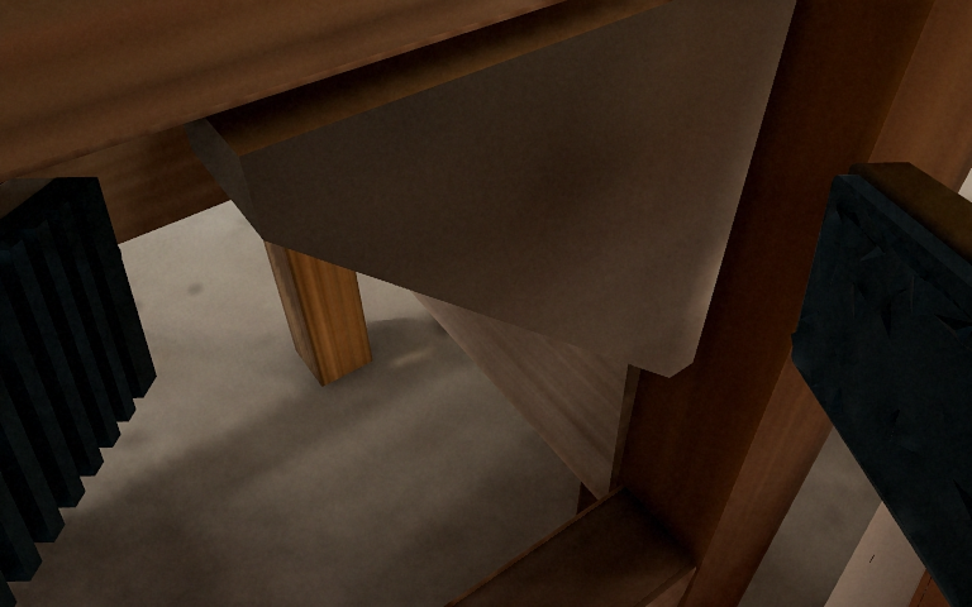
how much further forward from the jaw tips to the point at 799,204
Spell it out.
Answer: Four centimetres
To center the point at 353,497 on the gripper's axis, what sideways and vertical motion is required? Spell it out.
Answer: Left: eight centimetres, down: thirty centimetres
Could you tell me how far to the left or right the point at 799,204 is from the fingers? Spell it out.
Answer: Right: five centimetres
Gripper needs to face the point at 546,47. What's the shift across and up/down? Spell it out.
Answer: Right: one centimetre, up: two centimetres
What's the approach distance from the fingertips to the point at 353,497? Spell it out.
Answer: Twenty-seven centimetres
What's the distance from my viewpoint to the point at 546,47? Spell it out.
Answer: Seven centimetres
